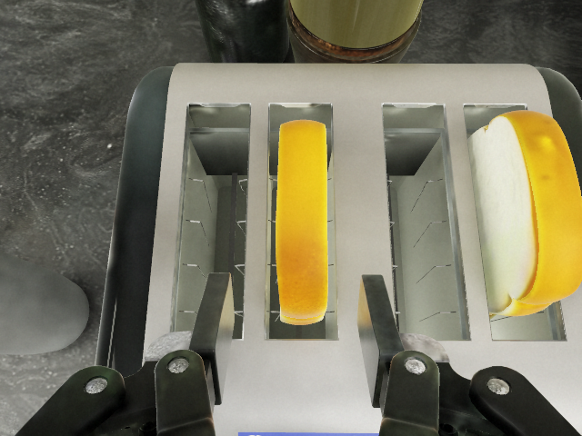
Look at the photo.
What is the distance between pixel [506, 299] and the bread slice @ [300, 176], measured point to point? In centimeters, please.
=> about 12.2 cm
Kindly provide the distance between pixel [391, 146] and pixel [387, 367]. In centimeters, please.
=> about 20.5 cm
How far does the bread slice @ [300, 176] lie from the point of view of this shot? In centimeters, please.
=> about 19.3 cm
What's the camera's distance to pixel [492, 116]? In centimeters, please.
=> about 29.2 cm
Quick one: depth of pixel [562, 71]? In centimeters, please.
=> about 49.3 cm
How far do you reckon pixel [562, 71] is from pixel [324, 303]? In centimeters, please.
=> about 44.8 cm
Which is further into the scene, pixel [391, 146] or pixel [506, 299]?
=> pixel [391, 146]
